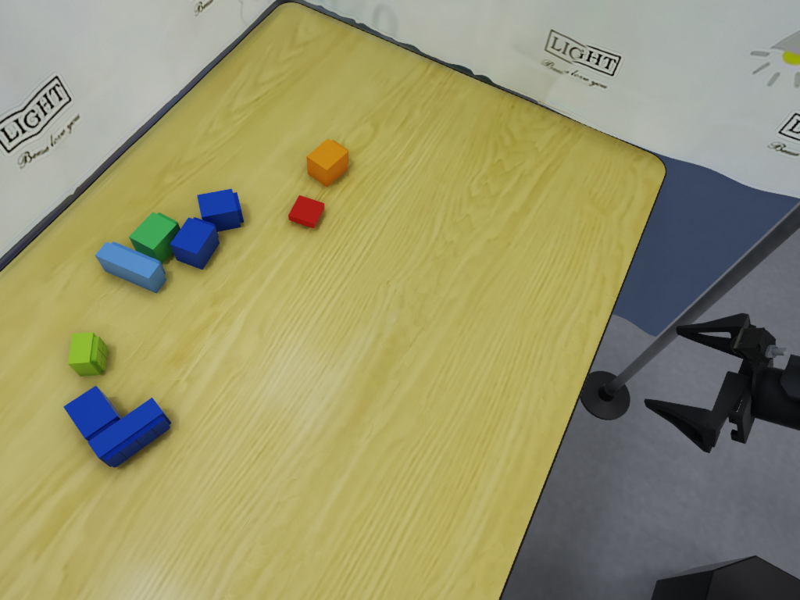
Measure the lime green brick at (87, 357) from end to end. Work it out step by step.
Physical span ≈ 4.4 cm
Edge pixels: (85, 375), (90, 332)
Apparent span = √((90 − 85)² + (375 − 332)²) = 43 px
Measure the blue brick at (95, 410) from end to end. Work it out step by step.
Physical span ≈ 3.6 cm
Edge pixels: (75, 424), (110, 401)
Apparent span = √((110 − 75)² + (424 − 401)²) = 42 px
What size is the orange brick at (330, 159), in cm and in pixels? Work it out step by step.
Physical span ≈ 5.3 cm
Edge pixels: (311, 176), (344, 147)
Apparent span = √((344 − 311)² + (176 − 147)²) = 44 px
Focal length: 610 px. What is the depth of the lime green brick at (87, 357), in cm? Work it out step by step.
Distance from the camera = focal length × physical span ÷ apparent span = 610 × 4.4 ÷ 43 = 62.4 cm
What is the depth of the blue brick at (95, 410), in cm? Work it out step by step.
Distance from the camera = focal length × physical span ÷ apparent span = 610 × 3.6 ÷ 42 = 52.3 cm
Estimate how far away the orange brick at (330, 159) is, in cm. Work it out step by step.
Distance from the camera = focal length × physical span ÷ apparent span = 610 × 5.3 ÷ 44 = 73.5 cm
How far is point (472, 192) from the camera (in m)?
0.756
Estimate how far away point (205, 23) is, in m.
0.771
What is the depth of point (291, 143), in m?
0.768
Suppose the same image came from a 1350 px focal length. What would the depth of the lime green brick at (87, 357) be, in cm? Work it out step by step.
Distance from the camera = focal length × physical span ÷ apparent span = 1350 × 4.4 ÷ 43 = 138.1 cm
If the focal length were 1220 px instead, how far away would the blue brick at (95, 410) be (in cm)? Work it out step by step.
Distance from the camera = focal length × physical span ÷ apparent span = 1220 × 3.6 ÷ 42 = 104.6 cm
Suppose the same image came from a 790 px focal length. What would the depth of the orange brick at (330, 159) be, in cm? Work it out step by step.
Distance from the camera = focal length × physical span ÷ apparent span = 790 × 5.3 ÷ 44 = 95.2 cm
